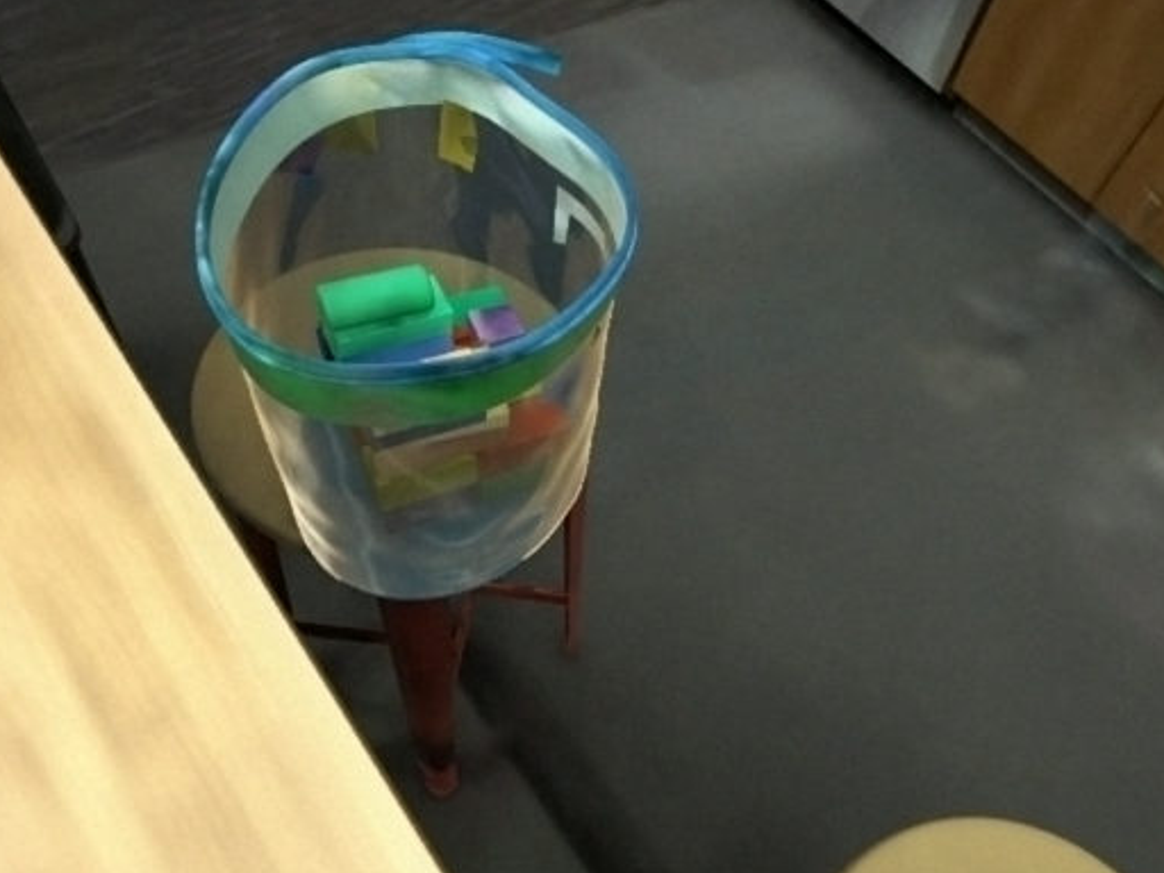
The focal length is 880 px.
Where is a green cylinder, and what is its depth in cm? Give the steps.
Location: (344, 308)
Endpoints: (320, 310), (431, 286)
Size in the image = sqrt((431 - 320)^2 + (310 - 286)^2) = 114 px
Physical size ≈ 7.4 cm
Depth = focal length * physical size / size in the image = 880 * 7.4 / 114 = 57.1 cm
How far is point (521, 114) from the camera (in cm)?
62.5
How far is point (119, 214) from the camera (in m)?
1.67
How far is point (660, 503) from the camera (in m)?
1.56
